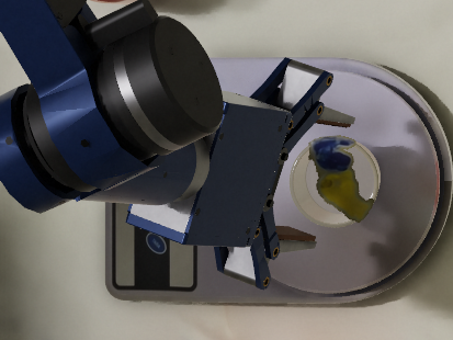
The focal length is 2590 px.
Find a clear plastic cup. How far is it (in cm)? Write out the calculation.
Location: (344, 183)
Edges: (314, 222), (354, 140)
Size in the image = √((354 − 314)² + (222 − 140)²) = 91 px
Physical size ≈ 5.7 cm
Depth = focal length × physical size / size in the image = 2590 × 5.7 / 91 = 162.2 cm
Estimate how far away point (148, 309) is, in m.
1.710
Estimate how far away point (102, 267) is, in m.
1.713
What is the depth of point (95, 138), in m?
1.242
